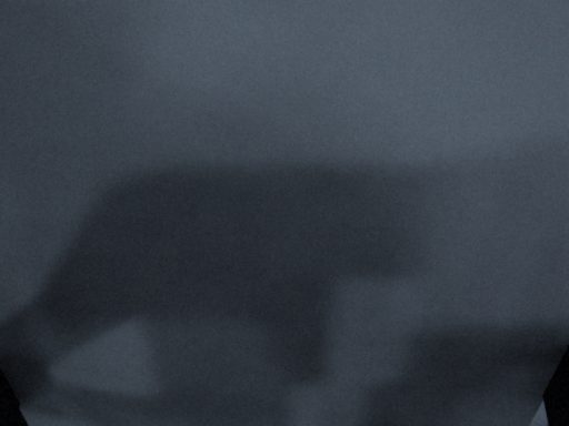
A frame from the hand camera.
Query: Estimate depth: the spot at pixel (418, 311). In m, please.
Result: Looks like 0.091m.
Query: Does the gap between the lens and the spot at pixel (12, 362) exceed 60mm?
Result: yes
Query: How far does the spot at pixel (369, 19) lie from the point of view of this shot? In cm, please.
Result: Depth: 6.0cm.
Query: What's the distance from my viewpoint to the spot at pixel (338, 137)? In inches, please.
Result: The spot at pixel (338, 137) sits about 2.7in away.
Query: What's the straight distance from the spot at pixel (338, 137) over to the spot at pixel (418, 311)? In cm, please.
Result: Roughly 3.5cm.
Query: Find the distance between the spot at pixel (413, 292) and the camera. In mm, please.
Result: It's about 88mm away.
